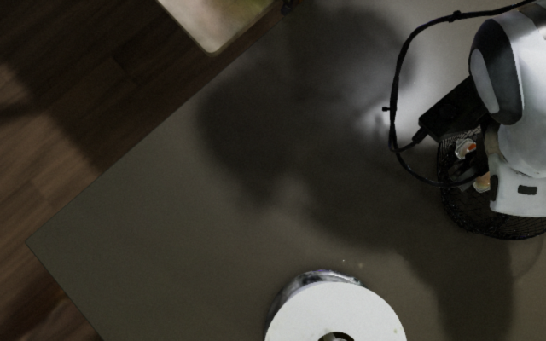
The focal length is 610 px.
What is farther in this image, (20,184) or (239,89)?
(20,184)

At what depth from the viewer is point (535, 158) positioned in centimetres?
60.8

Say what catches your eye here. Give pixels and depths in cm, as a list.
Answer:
- black mesh basket [467, 228]: 87.6 cm

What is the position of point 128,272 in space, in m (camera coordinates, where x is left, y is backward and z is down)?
(0.218, -0.914, 0.153)

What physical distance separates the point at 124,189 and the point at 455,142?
1.672 ft

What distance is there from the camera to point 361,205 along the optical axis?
91.5 centimetres

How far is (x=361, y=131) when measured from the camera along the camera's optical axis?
93.7 centimetres

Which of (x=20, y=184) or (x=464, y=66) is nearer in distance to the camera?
(x=464, y=66)

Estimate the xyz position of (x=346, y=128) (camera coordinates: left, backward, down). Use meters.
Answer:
(-0.114, -0.939, -0.065)

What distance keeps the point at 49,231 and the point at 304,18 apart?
0.520 m

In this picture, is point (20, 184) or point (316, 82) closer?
point (316, 82)

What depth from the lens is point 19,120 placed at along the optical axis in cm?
194.9

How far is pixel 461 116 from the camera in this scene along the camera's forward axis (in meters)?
0.722

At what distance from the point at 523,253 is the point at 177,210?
517mm

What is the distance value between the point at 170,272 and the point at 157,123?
1.078 m

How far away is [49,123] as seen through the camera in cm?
194.1

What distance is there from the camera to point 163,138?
95.1 cm

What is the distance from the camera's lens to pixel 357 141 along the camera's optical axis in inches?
36.77
